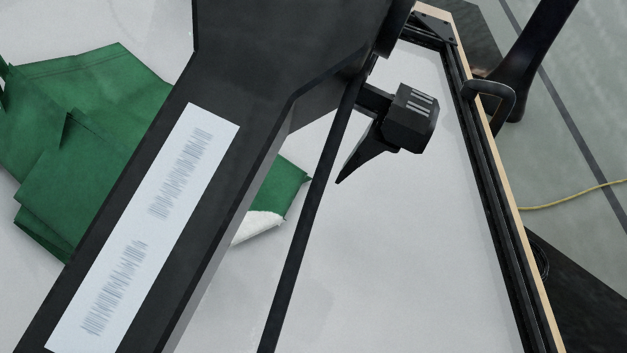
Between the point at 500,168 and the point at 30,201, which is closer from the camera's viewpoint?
the point at 30,201

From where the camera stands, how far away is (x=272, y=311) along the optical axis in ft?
0.748

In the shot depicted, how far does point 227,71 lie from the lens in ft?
0.779

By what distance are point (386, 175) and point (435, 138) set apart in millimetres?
125

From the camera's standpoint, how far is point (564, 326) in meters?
1.047

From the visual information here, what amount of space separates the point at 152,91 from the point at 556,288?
0.742 m

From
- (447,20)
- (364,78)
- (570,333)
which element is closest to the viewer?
(364,78)

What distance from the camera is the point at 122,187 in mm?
222

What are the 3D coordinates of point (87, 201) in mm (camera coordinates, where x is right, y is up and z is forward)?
(-156, -18, 484)

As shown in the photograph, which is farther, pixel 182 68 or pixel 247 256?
pixel 182 68

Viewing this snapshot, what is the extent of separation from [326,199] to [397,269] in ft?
0.315

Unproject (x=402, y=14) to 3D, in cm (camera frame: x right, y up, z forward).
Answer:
(3.3, 5.9, 25.6)

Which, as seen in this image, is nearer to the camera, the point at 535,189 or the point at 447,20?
the point at 447,20

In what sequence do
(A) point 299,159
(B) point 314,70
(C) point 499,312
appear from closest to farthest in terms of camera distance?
(B) point 314,70 < (C) point 499,312 < (A) point 299,159

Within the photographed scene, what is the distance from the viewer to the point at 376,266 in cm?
61.0

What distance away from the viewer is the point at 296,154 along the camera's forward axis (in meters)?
0.697

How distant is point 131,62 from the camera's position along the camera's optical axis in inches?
27.65

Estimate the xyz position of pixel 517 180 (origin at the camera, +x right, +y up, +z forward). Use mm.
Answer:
(701, -14, 2411)

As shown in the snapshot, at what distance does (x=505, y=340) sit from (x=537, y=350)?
2.9 centimetres

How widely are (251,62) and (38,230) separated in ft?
1.044

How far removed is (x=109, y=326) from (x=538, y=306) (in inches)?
19.30

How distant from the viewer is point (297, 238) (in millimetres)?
237

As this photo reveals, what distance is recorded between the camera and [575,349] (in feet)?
3.339
